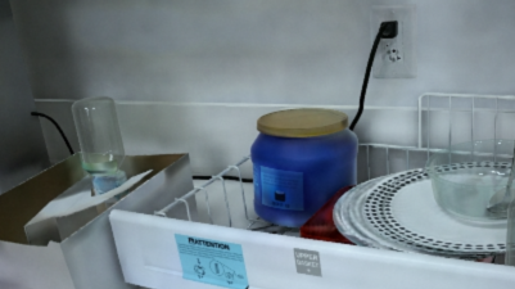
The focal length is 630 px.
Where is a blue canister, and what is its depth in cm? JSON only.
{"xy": [279, 201], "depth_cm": 94.7}
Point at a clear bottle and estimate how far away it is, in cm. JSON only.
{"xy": [100, 163], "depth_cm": 87.4}
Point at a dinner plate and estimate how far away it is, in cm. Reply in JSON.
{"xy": [375, 220], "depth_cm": 80.0}
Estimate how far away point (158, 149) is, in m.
1.258
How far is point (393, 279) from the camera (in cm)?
61.7
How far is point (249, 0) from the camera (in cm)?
108.3
